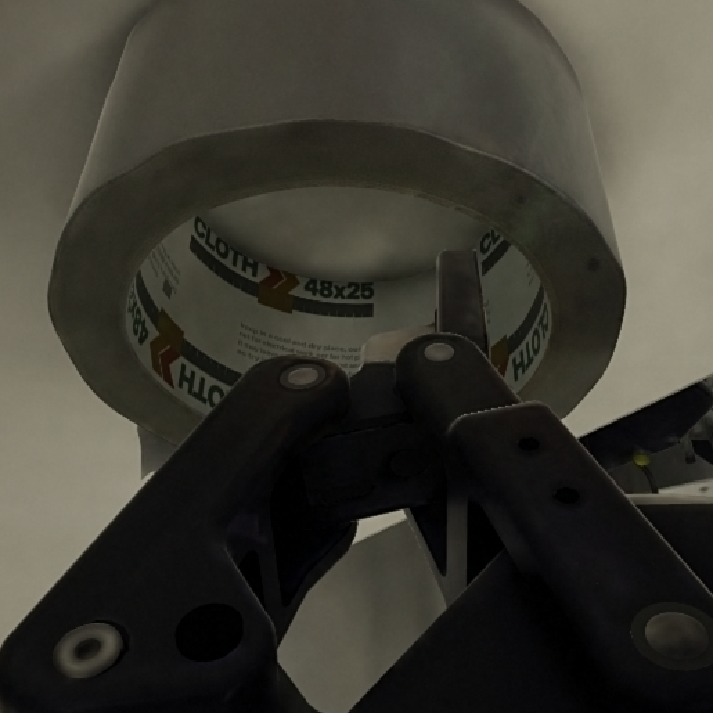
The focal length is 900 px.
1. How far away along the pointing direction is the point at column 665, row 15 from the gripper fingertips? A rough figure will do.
2 cm
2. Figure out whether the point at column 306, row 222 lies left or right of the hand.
left
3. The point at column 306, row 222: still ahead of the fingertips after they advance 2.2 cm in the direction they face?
yes
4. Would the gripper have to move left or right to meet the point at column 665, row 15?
right
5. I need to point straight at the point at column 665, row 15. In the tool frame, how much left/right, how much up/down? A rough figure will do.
right: 1 cm, then up: 5 cm
